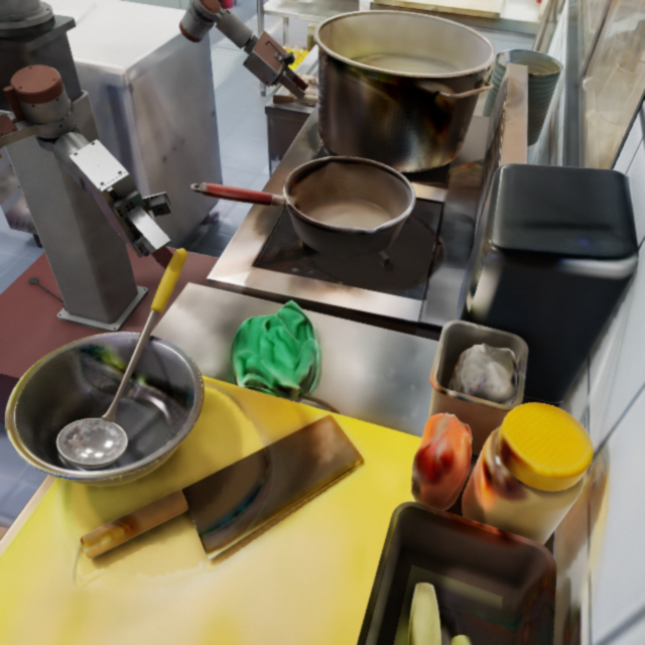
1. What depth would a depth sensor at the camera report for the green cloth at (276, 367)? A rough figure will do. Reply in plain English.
From where the picture was taken, the green cloth at (276, 367) is about 78 centimetres away.
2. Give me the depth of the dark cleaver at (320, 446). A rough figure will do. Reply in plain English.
From the lens, the dark cleaver at (320, 446) is about 69 centimetres away.
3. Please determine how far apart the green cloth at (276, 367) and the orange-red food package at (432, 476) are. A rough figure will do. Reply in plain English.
As the crow flies, the green cloth at (276, 367) to the orange-red food package at (432, 476) is 36 centimetres.
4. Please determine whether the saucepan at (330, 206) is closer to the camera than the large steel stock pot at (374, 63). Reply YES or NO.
YES
